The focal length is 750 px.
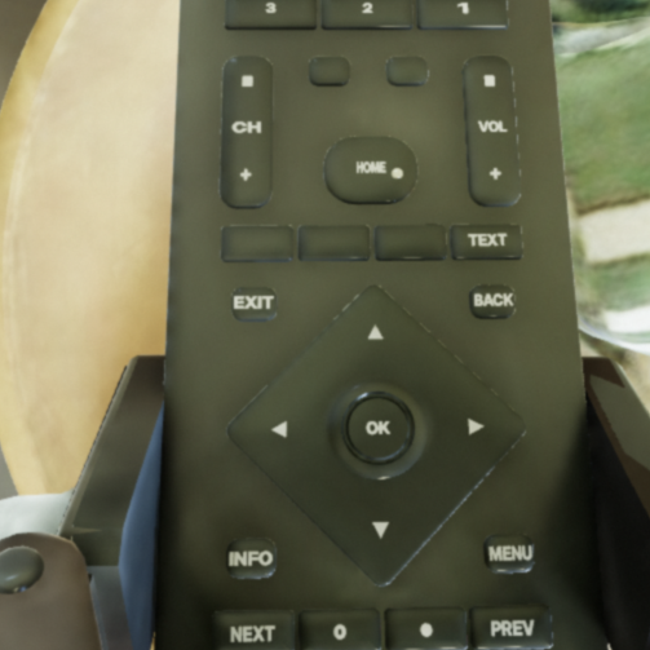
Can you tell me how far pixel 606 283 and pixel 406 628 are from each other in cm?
11.2

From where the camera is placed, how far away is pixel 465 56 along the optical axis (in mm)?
108

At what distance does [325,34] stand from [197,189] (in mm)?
30

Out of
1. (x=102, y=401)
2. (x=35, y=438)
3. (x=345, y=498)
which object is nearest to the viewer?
(x=345, y=498)

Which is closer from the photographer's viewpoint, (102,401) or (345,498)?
(345,498)

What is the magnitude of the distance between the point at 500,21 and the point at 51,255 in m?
0.143

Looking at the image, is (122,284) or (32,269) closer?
(32,269)

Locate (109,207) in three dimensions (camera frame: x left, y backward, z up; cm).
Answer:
(6.6, -22.7, 3.6)

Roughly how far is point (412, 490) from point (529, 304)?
0.096ft

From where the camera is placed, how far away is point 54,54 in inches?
7.22

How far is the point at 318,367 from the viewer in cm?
9.6

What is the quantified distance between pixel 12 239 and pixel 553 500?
14.9 cm

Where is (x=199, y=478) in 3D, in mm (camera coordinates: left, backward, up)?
(16, -94, -19)

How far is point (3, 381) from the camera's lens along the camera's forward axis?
0.188 m

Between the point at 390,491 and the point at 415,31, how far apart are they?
0.065m

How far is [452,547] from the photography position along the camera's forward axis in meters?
0.093

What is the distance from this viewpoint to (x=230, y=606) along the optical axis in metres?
0.090

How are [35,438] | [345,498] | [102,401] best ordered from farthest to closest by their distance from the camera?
1. [102,401]
2. [35,438]
3. [345,498]

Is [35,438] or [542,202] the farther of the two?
[35,438]

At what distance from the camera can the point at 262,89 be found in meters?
0.105

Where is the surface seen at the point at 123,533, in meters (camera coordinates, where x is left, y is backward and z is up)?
(0.020, -0.076, -0.021)

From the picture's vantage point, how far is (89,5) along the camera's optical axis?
0.609 feet

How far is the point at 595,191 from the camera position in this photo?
182 mm
